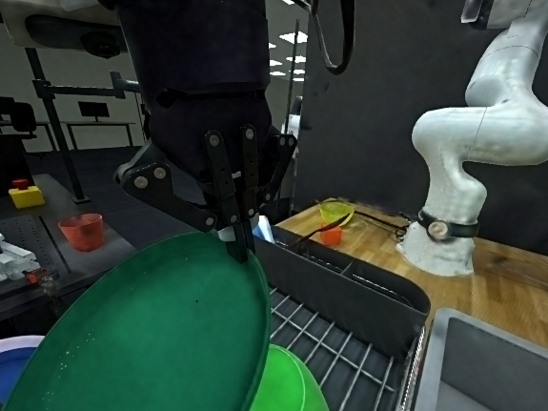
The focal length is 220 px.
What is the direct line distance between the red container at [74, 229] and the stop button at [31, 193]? 500 millimetres
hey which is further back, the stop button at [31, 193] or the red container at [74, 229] the stop button
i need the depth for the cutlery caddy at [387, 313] 273 millimetres
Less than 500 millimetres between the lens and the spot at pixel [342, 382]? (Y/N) Y
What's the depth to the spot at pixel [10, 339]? 355 millimetres
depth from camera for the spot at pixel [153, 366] 154 millimetres
